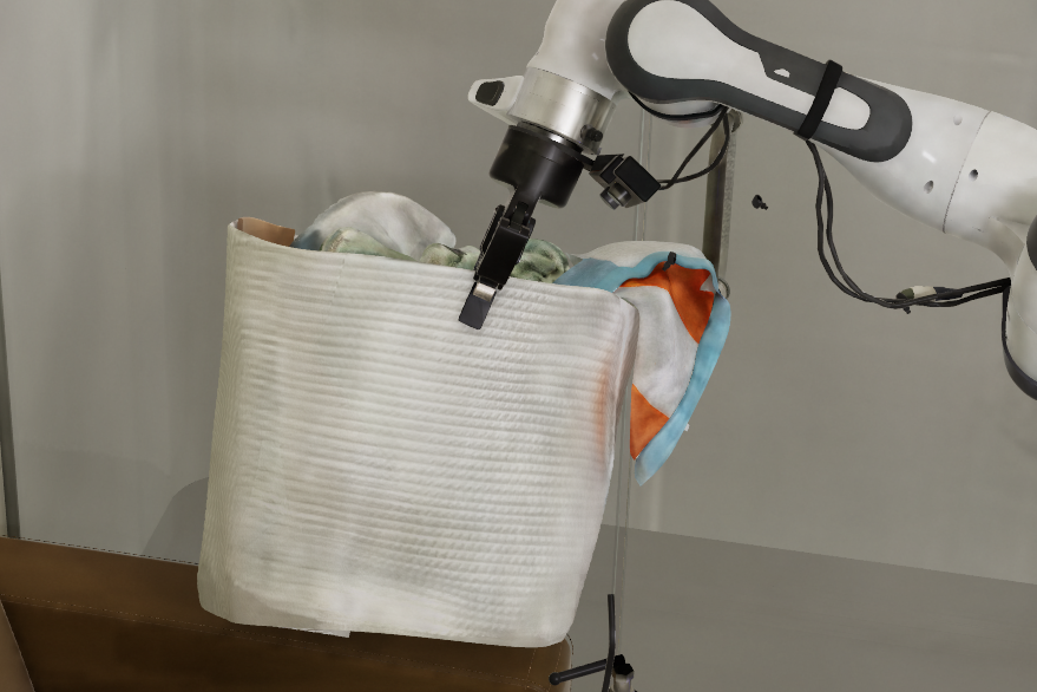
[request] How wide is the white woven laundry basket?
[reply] 0.37 meters
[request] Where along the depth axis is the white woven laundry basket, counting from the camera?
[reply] 2.16 meters
